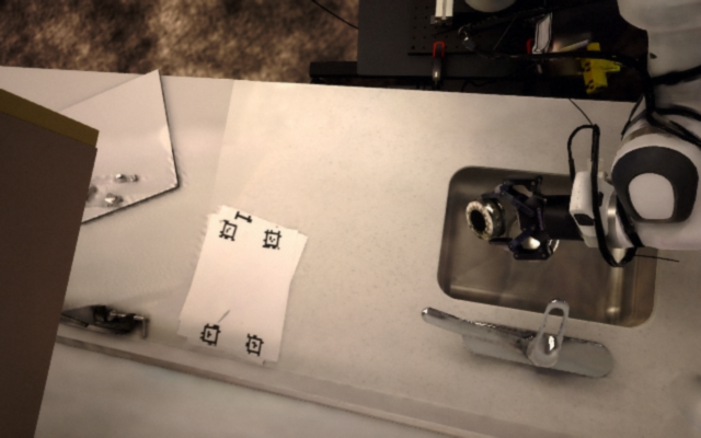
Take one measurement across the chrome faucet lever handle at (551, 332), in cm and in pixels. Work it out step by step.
Physical size ≈ 3.9 cm
Opposite edges: (539, 327), (562, 338)
Apparent size = sqrt((562 - 539)^2 + (338 - 327)^2) = 25 px
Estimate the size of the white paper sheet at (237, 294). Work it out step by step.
Physical size ≈ 27.6 cm
Opposite edges: (226, 351), (252, 223)
Apparent size = sqrt((252 - 226)^2 + (351 - 223)^2) = 131 px
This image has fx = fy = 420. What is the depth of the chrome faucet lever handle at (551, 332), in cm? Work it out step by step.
Distance from the camera = focal length * physical size / apparent size = 420 * 3.9 / 25 = 65.5 cm
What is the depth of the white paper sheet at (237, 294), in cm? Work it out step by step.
Distance from the camera = focal length * physical size / apparent size = 420 * 27.6 / 131 = 88.5 cm
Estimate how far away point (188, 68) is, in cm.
204.1
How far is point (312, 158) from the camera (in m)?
0.917
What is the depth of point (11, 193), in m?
0.356
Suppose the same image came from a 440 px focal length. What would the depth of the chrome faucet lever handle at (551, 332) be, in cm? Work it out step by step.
Distance from the camera = focal length * physical size / apparent size = 440 * 3.9 / 25 = 68.6 cm
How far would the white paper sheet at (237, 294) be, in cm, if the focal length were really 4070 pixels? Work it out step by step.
Distance from the camera = focal length * physical size / apparent size = 4070 * 27.6 / 131 = 857.5 cm
